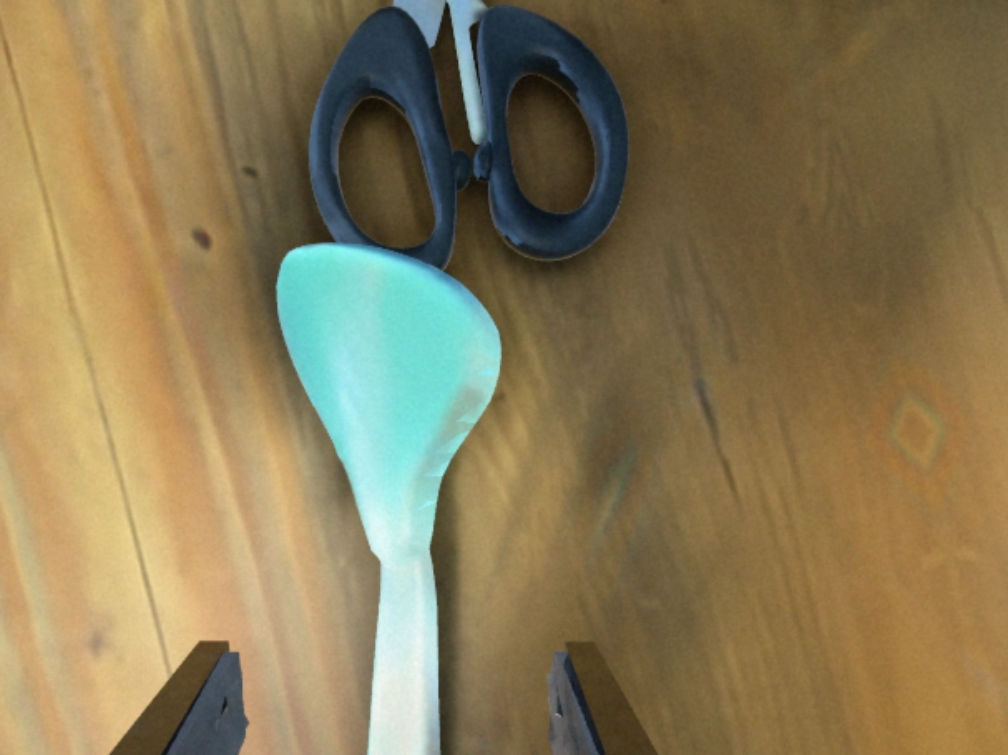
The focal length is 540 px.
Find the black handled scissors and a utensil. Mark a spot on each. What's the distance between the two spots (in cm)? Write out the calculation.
Black handled scissors: at (391, 58), depth ≈ 11.5 cm
Utensil: at (425, 345), depth ≈ 10.0 cm
Gap across the image ≈ 6.2 cm
Depth gap = 11.5 - 10.0 = 1.5 cm
Distance = √(gap across the image² + depth gap²) = √(6.2² + 1.5²) = 6.4 cm
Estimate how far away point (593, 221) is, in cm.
11.4
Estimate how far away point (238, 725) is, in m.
0.079
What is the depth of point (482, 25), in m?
0.116
